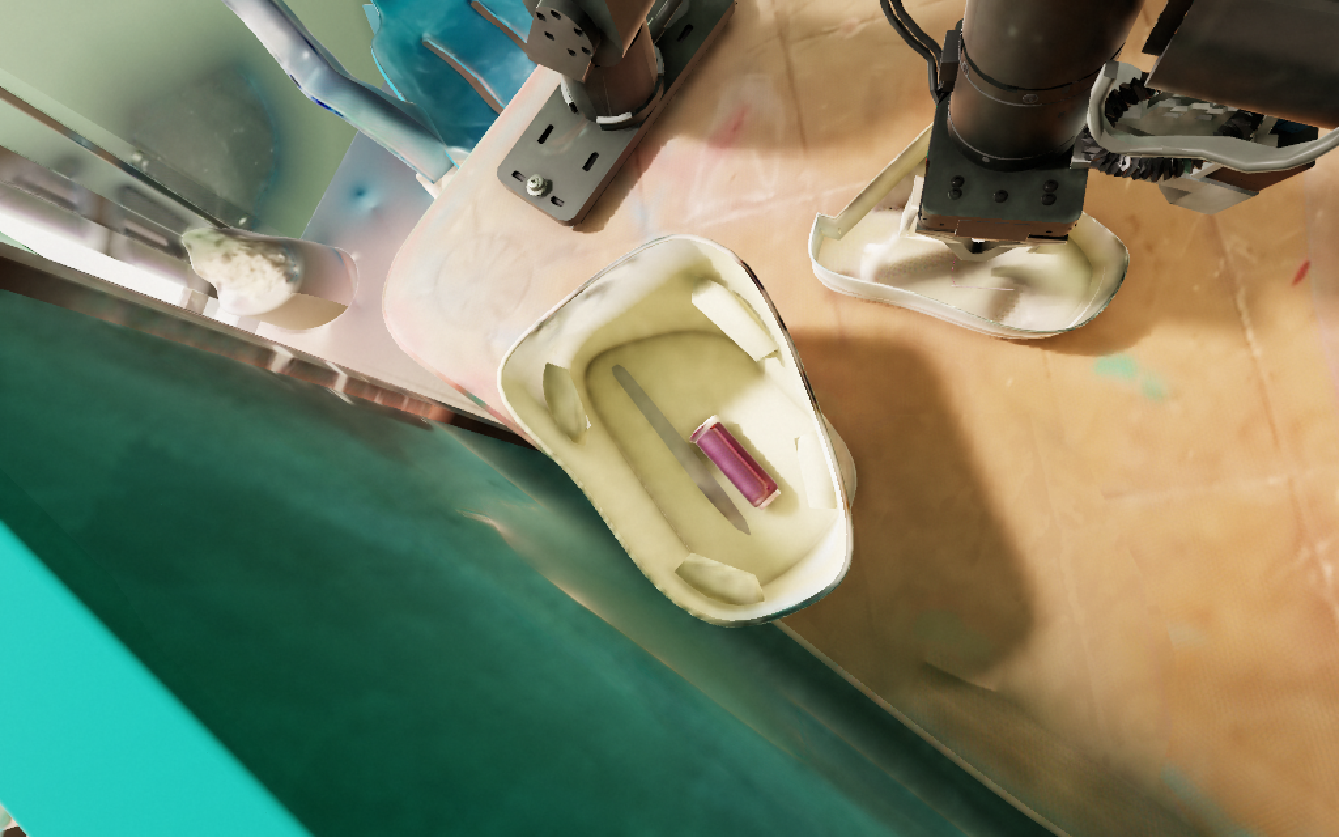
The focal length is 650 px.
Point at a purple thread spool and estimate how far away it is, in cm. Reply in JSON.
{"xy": [718, 450], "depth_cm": 39.1}
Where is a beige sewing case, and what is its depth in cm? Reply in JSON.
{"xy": [672, 328], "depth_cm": 42.5}
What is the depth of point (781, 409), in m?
0.41
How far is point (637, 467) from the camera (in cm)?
41.8
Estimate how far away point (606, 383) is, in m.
0.43
